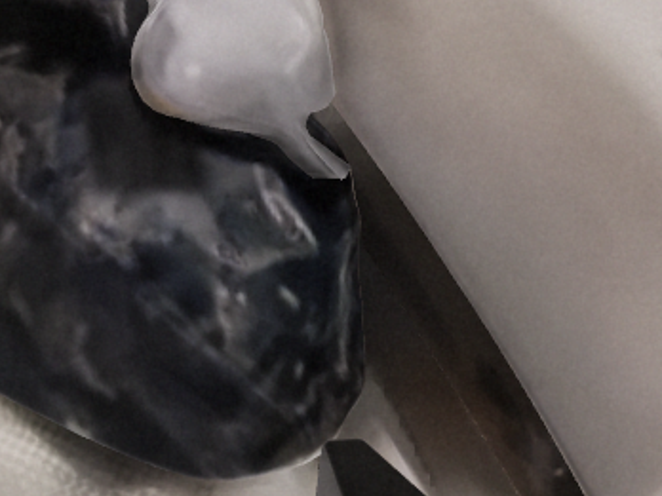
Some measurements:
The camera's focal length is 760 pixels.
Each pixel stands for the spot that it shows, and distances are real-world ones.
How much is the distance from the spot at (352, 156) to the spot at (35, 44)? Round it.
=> about 13cm
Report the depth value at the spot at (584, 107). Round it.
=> about 14cm
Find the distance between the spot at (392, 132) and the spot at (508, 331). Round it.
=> about 6cm
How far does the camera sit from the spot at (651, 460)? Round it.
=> about 14cm
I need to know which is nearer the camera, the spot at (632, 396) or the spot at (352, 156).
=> the spot at (632, 396)
